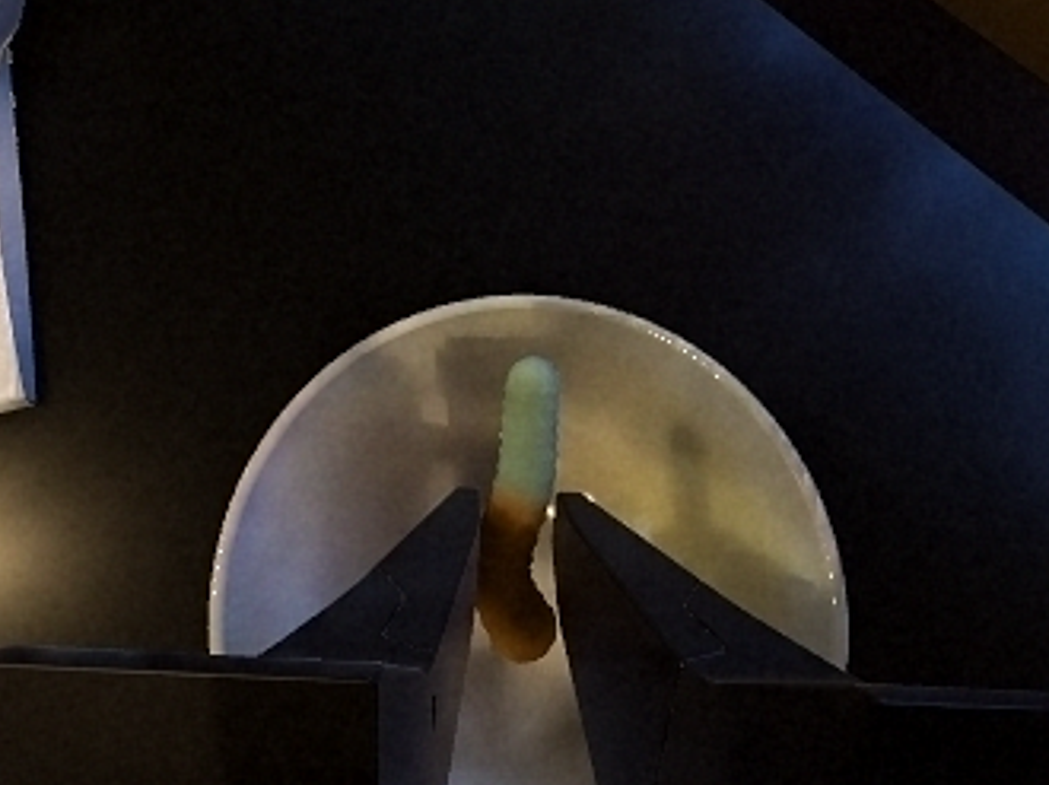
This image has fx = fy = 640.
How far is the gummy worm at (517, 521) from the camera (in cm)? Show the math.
Physical span ~ 5.0 cm
Endpoints: (515, 664), (520, 362)
Apparent span = sqrt((520 - 515)**2 + (664 - 362)**2) = 302 px
Depth = focal length * physical span / apparent span = 640 * 5.0 / 302 = 10.6 cm
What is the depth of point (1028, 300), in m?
0.200
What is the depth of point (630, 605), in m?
0.071
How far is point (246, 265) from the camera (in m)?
0.202
